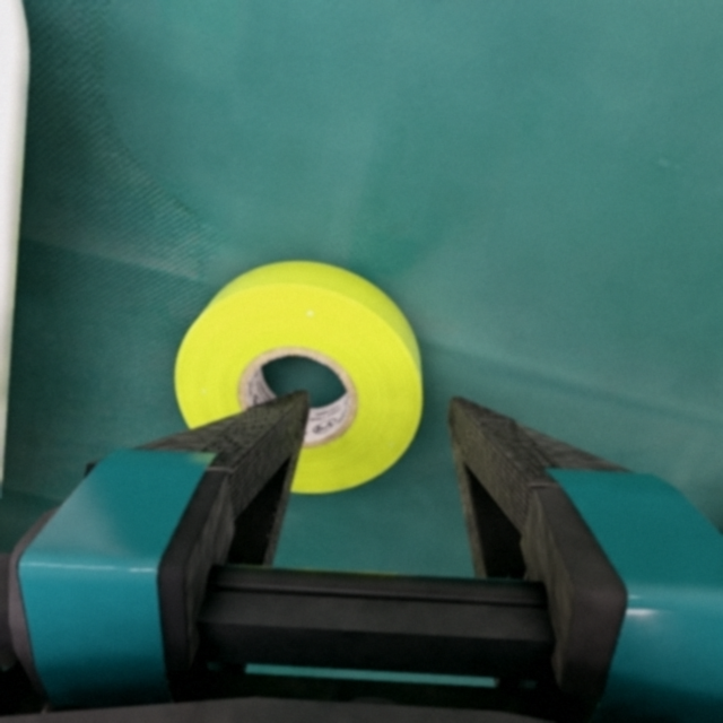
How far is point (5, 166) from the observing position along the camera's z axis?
11.4 centimetres

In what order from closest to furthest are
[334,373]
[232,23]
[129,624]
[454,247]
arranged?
[129,624], [232,23], [454,247], [334,373]

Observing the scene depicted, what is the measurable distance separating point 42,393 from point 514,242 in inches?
6.74

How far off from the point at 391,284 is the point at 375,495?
0.286ft

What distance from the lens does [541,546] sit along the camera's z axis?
85mm

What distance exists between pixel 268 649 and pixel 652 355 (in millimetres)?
147

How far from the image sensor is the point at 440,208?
0.154m

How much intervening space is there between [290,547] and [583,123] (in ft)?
0.610

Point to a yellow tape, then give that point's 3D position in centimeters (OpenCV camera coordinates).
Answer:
(290, 311), at (-2.0, -1.4, 15.2)

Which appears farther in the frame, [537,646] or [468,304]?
[468,304]

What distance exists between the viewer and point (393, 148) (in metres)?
0.147

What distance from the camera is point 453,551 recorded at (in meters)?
0.222

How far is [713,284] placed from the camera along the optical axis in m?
0.159

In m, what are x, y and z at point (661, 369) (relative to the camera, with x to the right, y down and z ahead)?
(0.096, 0.003, 0.174)

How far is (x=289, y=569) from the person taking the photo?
8.4cm

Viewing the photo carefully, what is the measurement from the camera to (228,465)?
9.5cm

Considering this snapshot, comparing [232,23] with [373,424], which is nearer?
[232,23]

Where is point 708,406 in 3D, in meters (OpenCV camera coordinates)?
(0.115, 0.015, 0.179)
